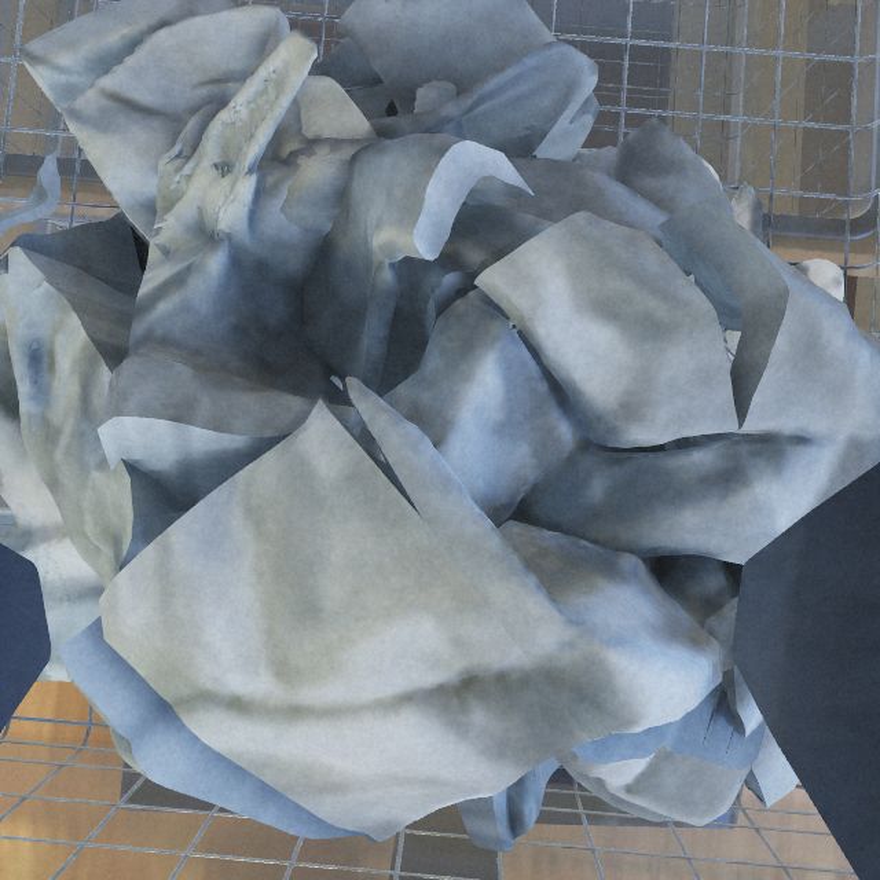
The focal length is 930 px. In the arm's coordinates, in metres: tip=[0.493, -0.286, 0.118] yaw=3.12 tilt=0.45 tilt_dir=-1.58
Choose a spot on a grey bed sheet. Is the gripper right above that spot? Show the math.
Grey bed sheet: pixel (330, 616)
Spot straight below the gripper: (416, 567)
Gap right in the picture ≈ -0.020 m
Gap up in the picture ≈ -0.011 m
Picture right, in the arm's axes = (cos(yaw), sin(yaw)) = (cos(3.12), sin(3.12)) = (-1.000, 0.022)
Picture up, in the arm's axes = (-sin(yaw), cos(yaw)) = (-0.022, -1.000)
Move = gap right × picture right + gap up × picture up = -0.020 × (-1.000, 0.022) + (-0.011) × (-0.022, -1.000) = (0.020, 0.011) m
New position = tip + move = (0.493, -0.286) + (0.020, 0.011) = (0.513, -0.275) m
Length of the move = √(0.020² + 0.011²) = 0.023 m
Lined up (within 0.02 m)? 0.023 ≥ 0.02, so no
